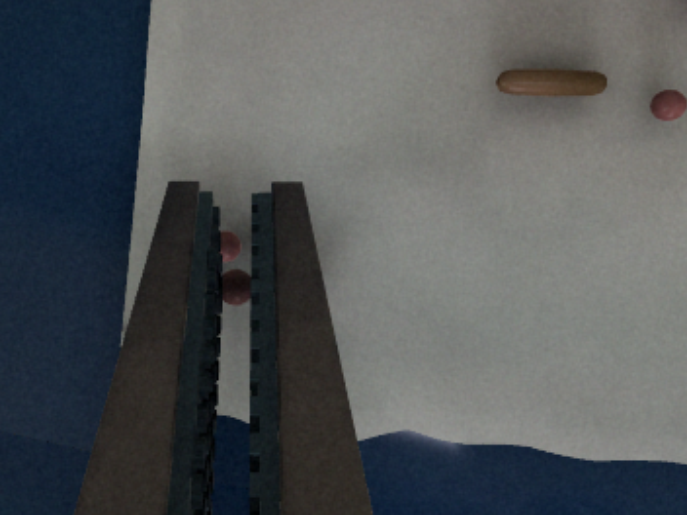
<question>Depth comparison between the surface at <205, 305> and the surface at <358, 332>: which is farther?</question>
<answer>Measured from the camera, the farther of the surface at <205, 305> and the surface at <358, 332> is the surface at <358, 332>.</answer>
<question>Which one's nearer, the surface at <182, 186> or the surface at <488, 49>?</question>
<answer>Looking at the surface at <182, 186> and the surface at <488, 49>, the camera sits closer to the surface at <182, 186>.</answer>
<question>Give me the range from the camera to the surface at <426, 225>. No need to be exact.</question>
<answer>In camera coordinates, the surface at <426, 225> has a depth of 13 cm.</answer>
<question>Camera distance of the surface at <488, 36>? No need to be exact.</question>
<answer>The surface at <488, 36> sits 13 cm from the camera.</answer>
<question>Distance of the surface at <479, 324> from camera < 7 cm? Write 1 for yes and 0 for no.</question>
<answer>0</answer>
